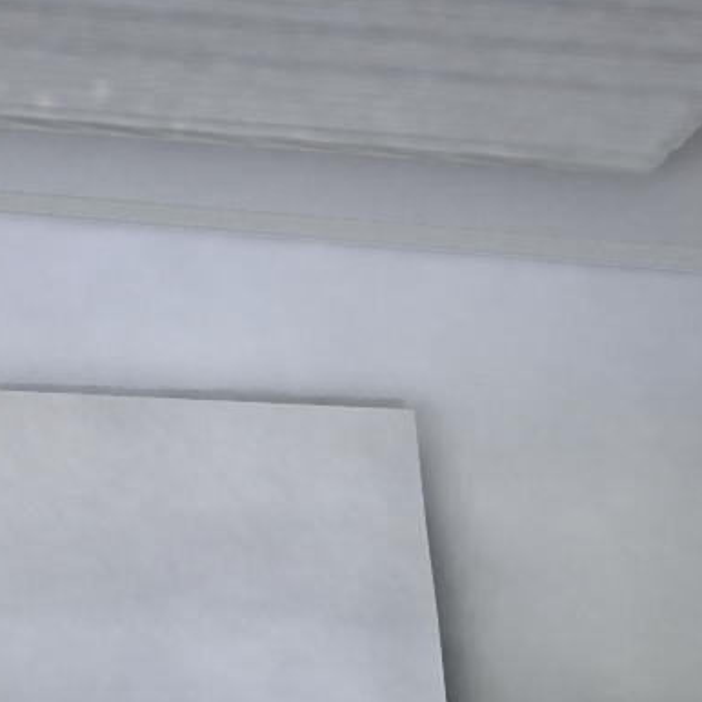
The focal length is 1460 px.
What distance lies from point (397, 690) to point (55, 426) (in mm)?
50

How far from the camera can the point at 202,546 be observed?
16.8cm

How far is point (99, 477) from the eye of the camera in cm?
17.0

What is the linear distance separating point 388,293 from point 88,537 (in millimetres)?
46

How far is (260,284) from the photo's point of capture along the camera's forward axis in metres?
0.177

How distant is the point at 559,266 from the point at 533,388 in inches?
0.60

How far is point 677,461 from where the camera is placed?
17.8cm

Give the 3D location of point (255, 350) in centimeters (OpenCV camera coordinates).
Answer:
(-1.2, 0.0, 17.6)

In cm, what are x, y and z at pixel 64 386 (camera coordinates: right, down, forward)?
(-3.4, 0.4, 17.4)

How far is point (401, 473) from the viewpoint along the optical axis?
0.564 feet

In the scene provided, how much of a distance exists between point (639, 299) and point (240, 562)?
0.058 metres

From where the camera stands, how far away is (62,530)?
0.168 meters

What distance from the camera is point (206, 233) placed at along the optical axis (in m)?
0.177

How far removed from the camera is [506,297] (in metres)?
0.179

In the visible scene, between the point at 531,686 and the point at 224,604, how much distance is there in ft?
0.125

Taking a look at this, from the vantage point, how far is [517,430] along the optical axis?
0.581ft

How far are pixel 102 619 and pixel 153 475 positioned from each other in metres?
0.018

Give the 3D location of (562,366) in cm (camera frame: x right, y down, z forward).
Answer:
(2.5, 0.2, 17.8)
